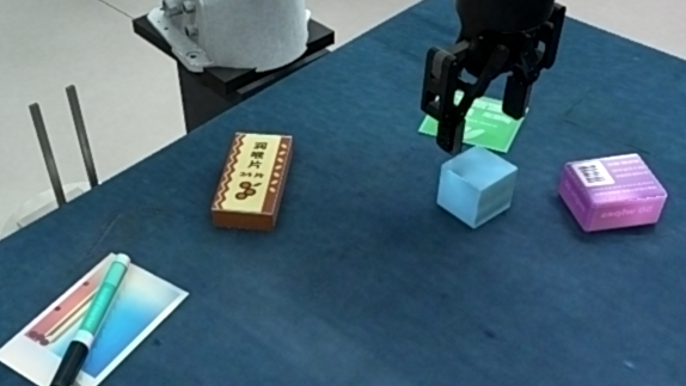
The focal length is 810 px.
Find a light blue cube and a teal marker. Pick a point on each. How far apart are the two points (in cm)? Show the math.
Light blue cube: pixel (463, 187), depth ≈ 73.7 cm
Teal marker: pixel (118, 269), depth ≈ 71.1 cm
Offset across the image ≈ 31.9 cm
Depth offset = 73.7 − 71.1 = 2.6 cm
Total distance = √(offset across the image² + depth offset²) = √(31.9² + 2.6²) = 32.0 cm
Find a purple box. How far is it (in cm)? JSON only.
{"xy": [632, 182], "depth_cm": 73.4}
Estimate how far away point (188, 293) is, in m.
0.71
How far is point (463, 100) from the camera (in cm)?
65.3
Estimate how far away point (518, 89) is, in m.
0.71
